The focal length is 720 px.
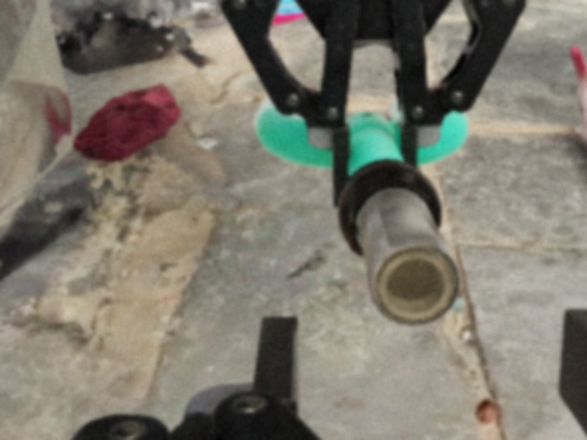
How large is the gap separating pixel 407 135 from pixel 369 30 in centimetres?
5.0

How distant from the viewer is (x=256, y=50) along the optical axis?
12.36 inches

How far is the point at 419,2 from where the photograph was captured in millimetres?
303

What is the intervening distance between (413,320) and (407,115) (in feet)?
0.475

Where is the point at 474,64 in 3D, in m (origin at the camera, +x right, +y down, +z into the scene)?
(0.081, -0.070, 0.312)

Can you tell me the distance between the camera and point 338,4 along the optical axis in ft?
0.998

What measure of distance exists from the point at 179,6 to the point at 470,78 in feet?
2.427

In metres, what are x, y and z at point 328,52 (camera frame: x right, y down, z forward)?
(0.016, -0.073, 0.310)

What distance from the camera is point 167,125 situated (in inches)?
28.22

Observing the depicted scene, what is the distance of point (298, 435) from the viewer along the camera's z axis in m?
0.109

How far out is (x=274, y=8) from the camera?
310 mm

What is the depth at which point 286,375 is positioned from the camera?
13.3cm

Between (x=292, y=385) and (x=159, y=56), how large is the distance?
2.661 feet

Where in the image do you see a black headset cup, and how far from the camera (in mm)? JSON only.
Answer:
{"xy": [395, 173], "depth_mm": 252}

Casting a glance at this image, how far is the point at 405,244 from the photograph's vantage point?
0.191m
